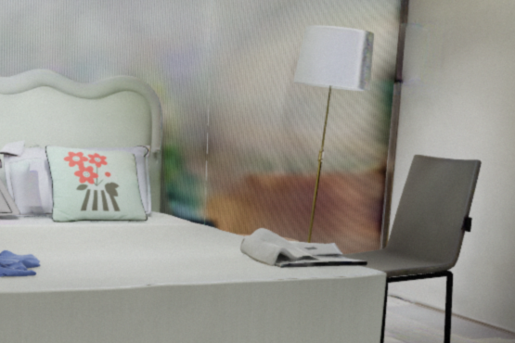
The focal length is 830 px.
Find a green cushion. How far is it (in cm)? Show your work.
Pixel: (111, 185)
Endpoints: (52, 184), (138, 182)
Span in pixels = sqrt((138 - 52)**2 + (184 - 182)**2) = 86 px
True span ~ 38.8 cm
Distance = focal length * true span / span in pixels = 830 * 38.8 / 86 = 374.5 cm
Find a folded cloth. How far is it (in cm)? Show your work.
Pixel: (303, 256)
Endpoints: (241, 242), (355, 266)
Span in pixels = sqrt((355 - 241)**2 + (266 - 242)**2) = 116 px
True span ~ 39.0 cm
Distance = focal length * true span / span in pixels = 830 * 39.0 / 116 = 279.1 cm
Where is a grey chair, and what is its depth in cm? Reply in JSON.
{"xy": [409, 257], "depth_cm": 333.7}
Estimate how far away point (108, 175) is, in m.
3.686
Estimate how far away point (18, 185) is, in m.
3.739
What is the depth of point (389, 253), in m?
3.414
